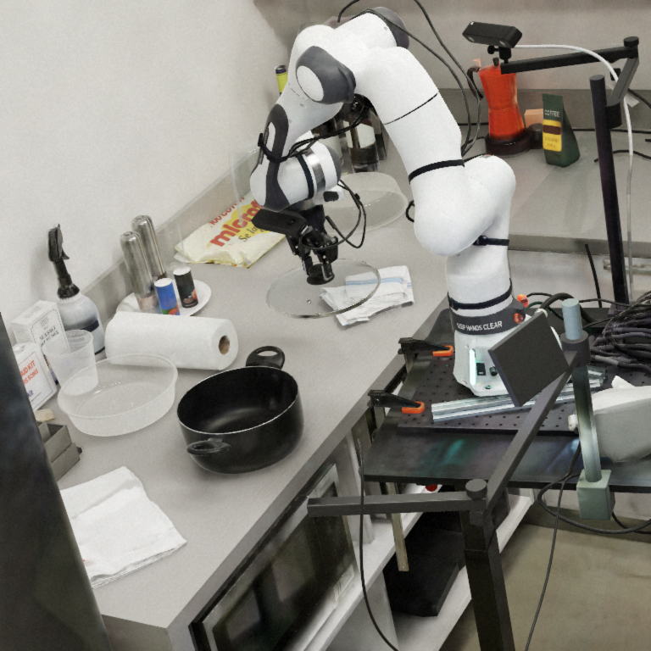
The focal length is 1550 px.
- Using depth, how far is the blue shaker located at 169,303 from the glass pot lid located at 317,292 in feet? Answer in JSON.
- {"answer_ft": 1.6}
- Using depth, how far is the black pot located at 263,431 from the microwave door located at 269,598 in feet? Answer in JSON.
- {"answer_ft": 1.1}
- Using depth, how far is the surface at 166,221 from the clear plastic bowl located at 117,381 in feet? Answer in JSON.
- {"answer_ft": 2.0}
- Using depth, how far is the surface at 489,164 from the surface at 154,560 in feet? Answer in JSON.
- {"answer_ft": 3.0}
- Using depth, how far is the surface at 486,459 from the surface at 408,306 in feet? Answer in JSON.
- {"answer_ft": 2.7}
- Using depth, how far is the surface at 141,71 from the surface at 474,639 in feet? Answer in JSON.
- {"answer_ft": 5.3}
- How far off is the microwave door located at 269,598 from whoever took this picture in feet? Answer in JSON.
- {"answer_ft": 9.7}
